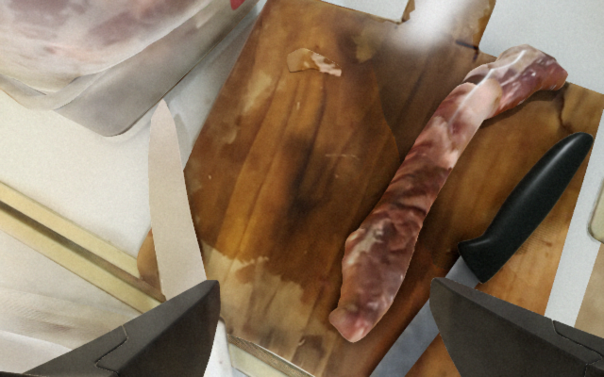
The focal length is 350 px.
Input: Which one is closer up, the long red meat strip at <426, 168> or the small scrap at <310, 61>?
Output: The long red meat strip is closer.
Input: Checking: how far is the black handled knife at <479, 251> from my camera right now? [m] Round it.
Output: Depth: 0.25 m.
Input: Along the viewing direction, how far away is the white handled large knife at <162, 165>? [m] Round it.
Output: That's 0.30 m.
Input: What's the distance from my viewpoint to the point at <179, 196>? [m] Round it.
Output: That's 0.29 m.
